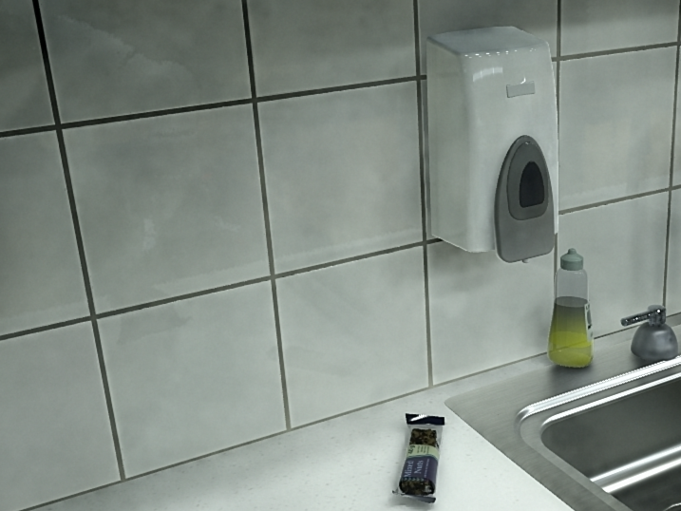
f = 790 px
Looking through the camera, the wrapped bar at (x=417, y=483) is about 0.823 meters away.
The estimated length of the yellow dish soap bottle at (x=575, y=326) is 0.131 meters.
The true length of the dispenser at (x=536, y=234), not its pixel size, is 0.146 meters.
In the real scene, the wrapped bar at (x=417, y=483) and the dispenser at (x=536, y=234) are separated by 0.310 meters, point to point.
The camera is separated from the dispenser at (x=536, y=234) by 0.909 meters.
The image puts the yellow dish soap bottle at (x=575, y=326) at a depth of 1.042 meters.
